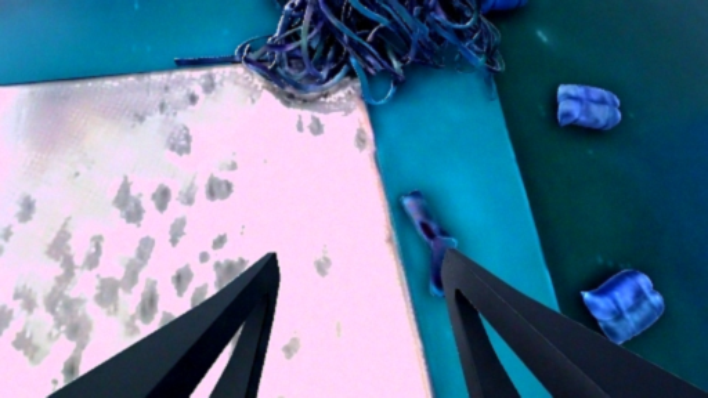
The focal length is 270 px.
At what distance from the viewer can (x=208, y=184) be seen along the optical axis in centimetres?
17.1

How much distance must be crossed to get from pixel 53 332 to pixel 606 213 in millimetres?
372

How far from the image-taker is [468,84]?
21.6 cm

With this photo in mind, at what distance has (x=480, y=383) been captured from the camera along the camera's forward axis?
79 mm

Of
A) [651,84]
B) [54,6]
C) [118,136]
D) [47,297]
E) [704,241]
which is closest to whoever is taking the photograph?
[47,297]

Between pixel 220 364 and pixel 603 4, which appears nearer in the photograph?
pixel 220 364

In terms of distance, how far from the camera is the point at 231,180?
6.83 inches

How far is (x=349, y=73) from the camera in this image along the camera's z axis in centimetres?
20.3

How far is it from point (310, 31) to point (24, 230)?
0.221 metres

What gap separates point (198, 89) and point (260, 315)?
165 millimetres

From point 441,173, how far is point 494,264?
0.232ft

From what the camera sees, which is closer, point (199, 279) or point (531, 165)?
point (199, 279)

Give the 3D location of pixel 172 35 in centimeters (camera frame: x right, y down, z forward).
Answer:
(-13.3, -12.0, 20.0)

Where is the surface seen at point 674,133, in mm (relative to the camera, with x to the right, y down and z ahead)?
(286, -59, 244)

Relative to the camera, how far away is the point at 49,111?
0.172 metres

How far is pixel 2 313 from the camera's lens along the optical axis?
0.472 feet

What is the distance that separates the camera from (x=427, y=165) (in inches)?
7.70

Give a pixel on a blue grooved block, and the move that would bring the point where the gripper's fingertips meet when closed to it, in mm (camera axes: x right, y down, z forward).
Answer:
(620,293), offset (179, 40, 79)
